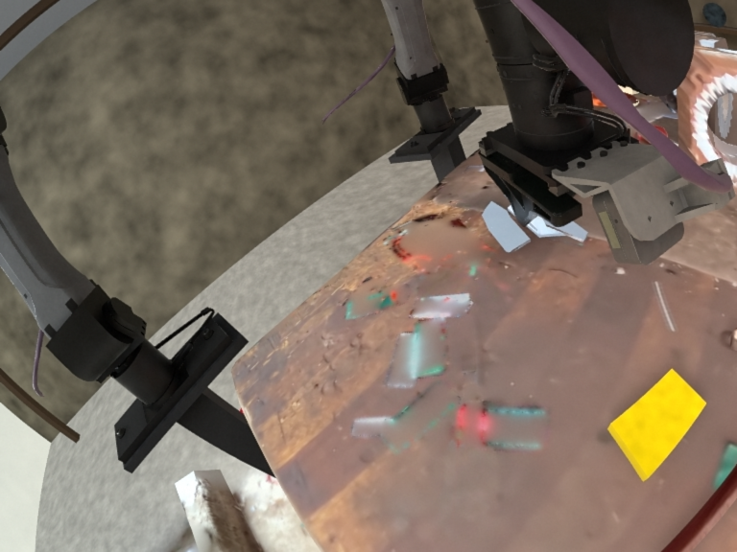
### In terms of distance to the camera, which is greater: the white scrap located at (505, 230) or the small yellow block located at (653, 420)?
white scrap

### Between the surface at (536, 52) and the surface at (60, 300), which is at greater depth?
surface at (60, 300)

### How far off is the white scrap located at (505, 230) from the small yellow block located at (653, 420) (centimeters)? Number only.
20.5

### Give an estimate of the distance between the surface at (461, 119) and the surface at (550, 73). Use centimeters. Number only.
47.3

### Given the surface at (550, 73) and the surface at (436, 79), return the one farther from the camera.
surface at (436, 79)

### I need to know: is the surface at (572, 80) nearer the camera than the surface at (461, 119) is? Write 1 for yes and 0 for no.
1

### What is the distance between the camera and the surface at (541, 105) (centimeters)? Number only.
14.7

